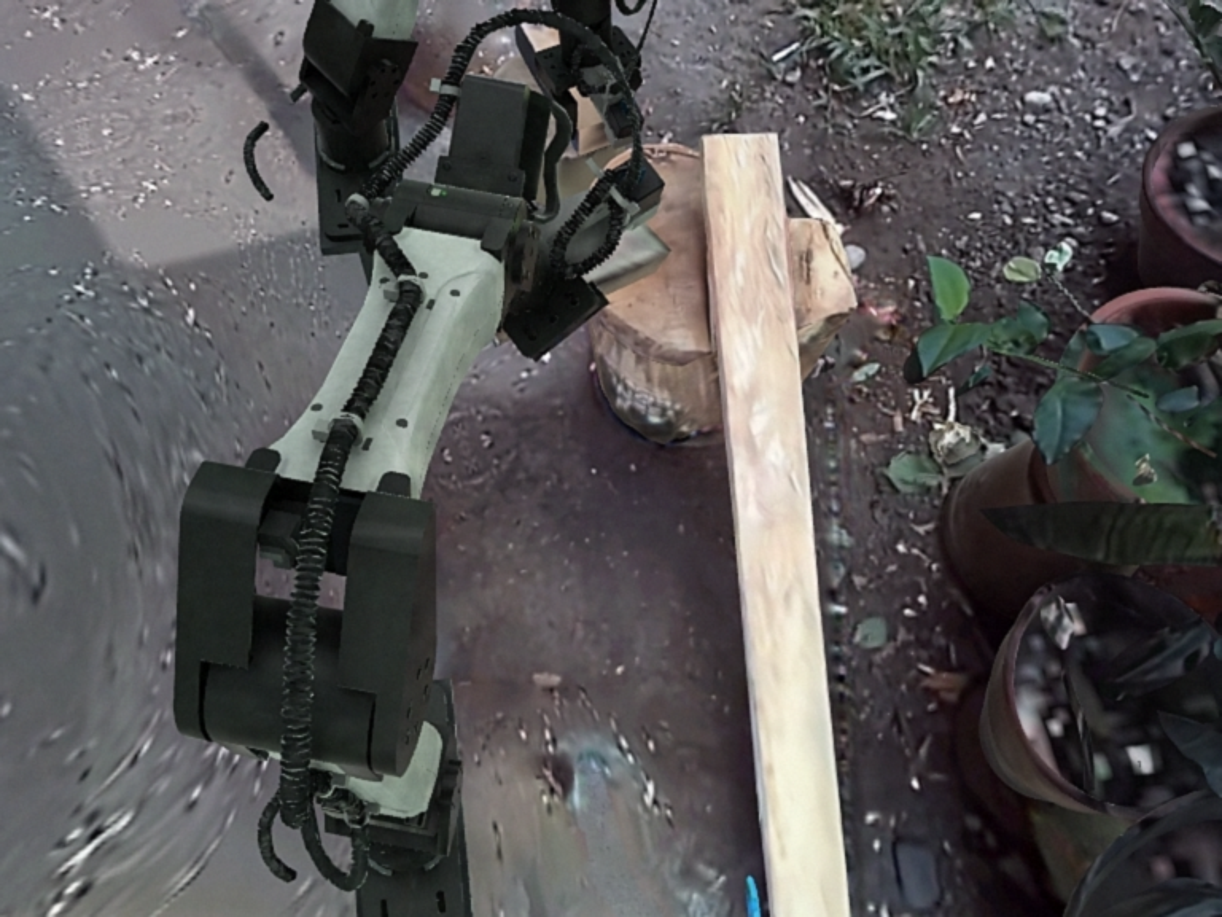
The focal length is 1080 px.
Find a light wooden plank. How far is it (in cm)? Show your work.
Position in the image: (782, 499)
Edge pixels: (733, 530), (812, 522)
Size in the image = sqrt((812 - 733)^2 + (530 - 522)^2) = 79 px
True size: about 7.3 cm
Distance = focal length * true size / size in the image = 1080 * 7.3 / 79 = 99.8 cm
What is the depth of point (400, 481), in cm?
41.5
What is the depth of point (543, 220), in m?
0.67
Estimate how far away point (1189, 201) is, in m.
1.15
